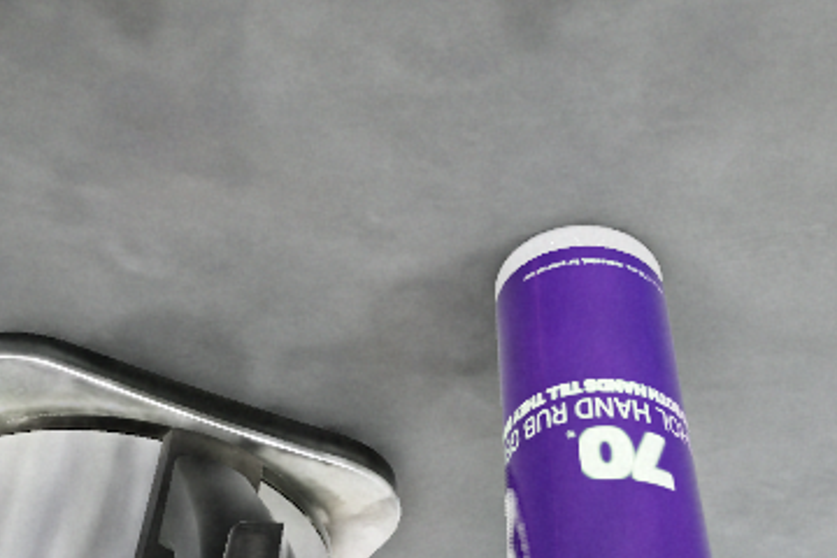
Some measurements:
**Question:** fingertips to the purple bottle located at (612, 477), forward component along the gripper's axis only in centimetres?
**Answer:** 9.8 cm

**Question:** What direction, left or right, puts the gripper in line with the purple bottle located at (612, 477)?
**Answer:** right

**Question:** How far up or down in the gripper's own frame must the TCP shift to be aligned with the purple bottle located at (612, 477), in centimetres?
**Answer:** down 3.2 cm

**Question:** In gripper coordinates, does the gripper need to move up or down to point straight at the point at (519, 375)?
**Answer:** down

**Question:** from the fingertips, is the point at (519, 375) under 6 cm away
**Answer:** no

